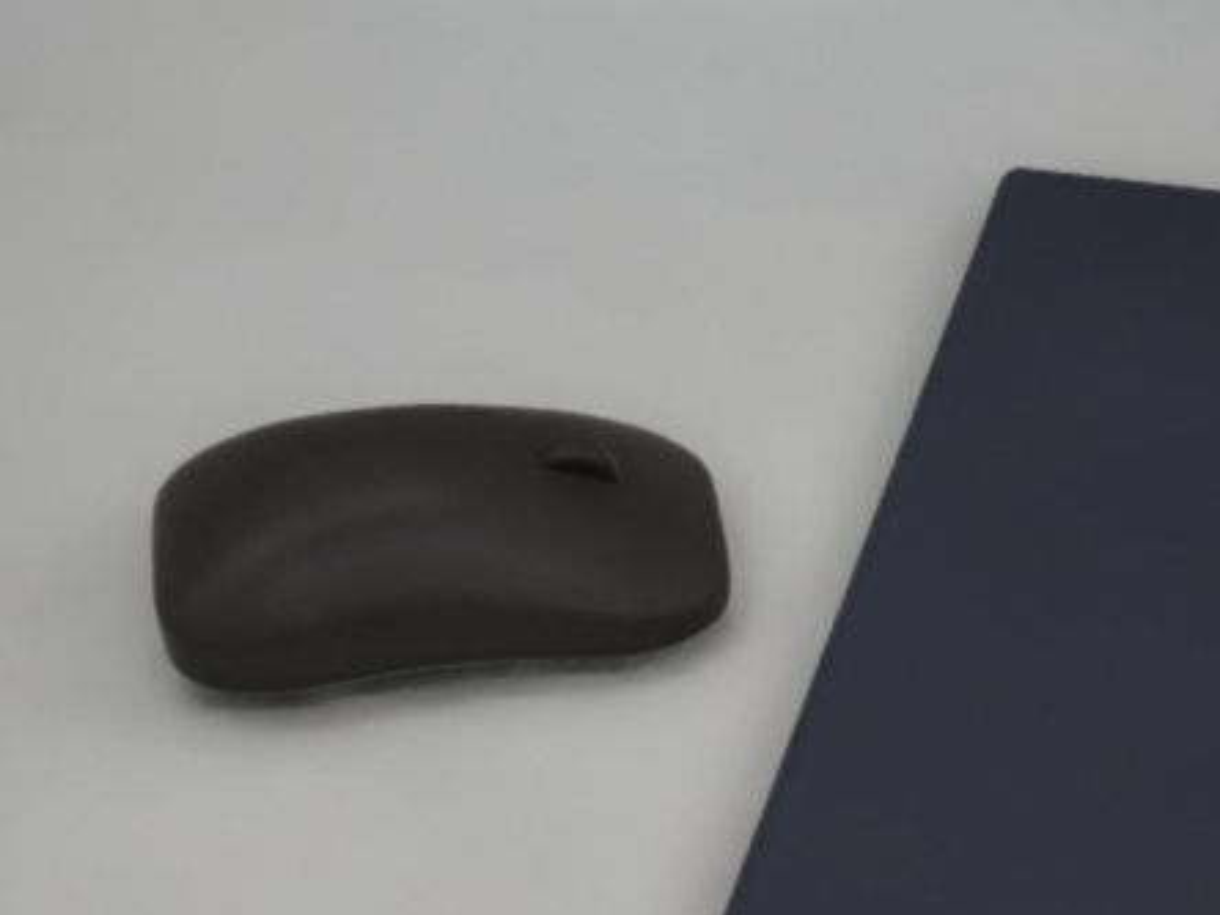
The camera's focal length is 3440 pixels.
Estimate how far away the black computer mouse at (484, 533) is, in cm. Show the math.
Actual span ≈ 10.9 cm
Edge pixels: (151, 569), (719, 508)
Span in the image = sqrt((719 - 151)^2 + (569 - 508)^2) = 571 px
Depth = focal length * actual span / span in the image = 3440 * 10.9 / 571 = 65.7 cm
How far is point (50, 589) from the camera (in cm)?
68.4
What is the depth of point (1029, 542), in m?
0.668
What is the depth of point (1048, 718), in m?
0.631
